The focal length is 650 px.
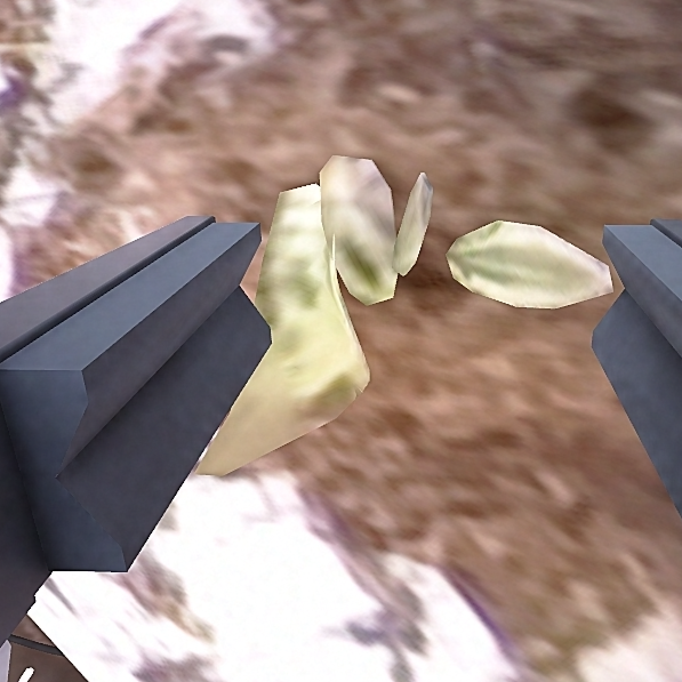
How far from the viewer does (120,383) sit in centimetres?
6.5

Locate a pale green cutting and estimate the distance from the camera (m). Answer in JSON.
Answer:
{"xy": [367, 246], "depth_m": 0.193}

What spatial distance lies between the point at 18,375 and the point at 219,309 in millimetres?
46

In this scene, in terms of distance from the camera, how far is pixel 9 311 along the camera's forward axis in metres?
0.068

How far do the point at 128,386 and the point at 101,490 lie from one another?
11 mm

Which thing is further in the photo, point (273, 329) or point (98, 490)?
point (273, 329)

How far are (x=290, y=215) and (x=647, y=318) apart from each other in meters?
0.138

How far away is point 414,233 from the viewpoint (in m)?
0.159

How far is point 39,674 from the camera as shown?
2.735ft

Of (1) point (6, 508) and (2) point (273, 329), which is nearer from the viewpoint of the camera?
(1) point (6, 508)

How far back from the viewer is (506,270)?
6.62 inches

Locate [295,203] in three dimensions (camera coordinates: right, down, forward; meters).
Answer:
(-0.013, -0.043, 0.208)

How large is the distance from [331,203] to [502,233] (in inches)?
2.34

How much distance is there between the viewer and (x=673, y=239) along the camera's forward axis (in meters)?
0.087

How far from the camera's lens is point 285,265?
0.686 ft

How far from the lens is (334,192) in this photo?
20.3cm

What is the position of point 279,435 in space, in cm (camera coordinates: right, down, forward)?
(-1.8, 3.0, 21.1)
